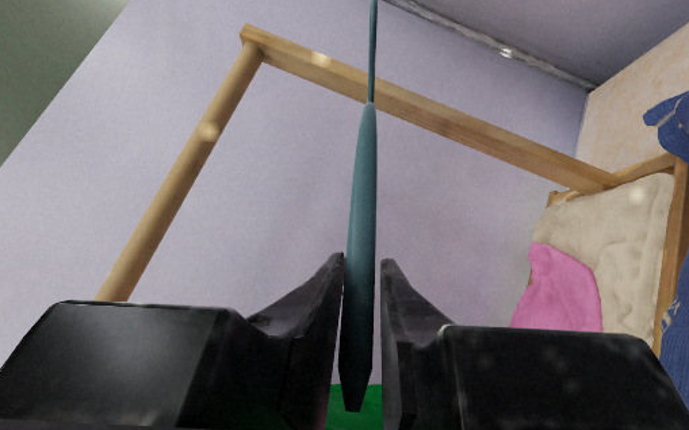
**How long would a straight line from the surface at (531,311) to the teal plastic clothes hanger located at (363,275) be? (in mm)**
The surface at (531,311) and the teal plastic clothes hanger located at (363,275) are 414mm apart.

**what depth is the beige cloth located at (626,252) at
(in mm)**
The distance between the lens and the beige cloth located at (626,252) is 364mm.

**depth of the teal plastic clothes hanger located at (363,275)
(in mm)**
Looking through the camera, the teal plastic clothes hanger located at (363,275) is about 137mm away.

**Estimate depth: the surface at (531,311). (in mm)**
The distance between the camera and the surface at (531,311) comes out to 458mm.

